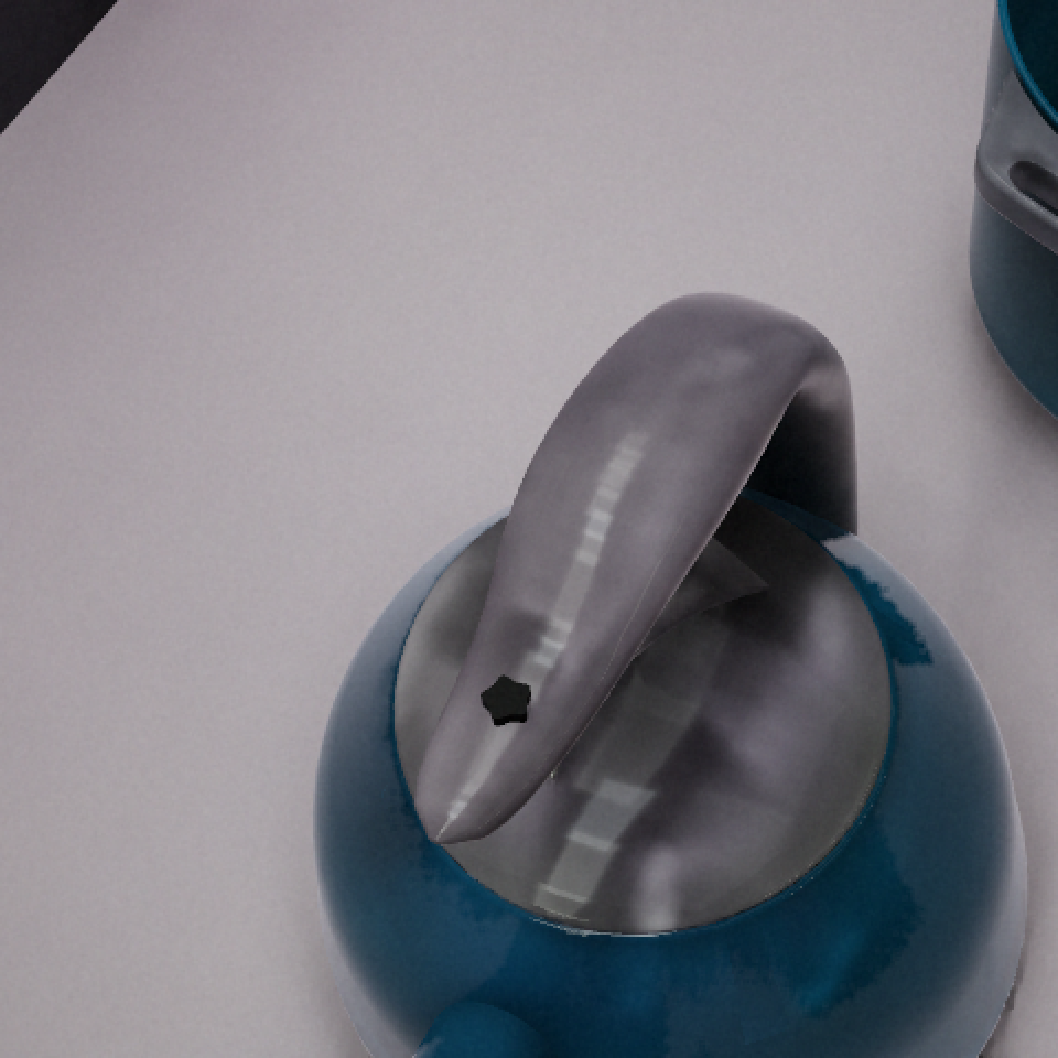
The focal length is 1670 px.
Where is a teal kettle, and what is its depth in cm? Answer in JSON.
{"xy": [408, 953], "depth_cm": 24.6}
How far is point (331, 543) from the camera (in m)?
0.344
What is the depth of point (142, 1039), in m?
0.296
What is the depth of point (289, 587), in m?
0.340
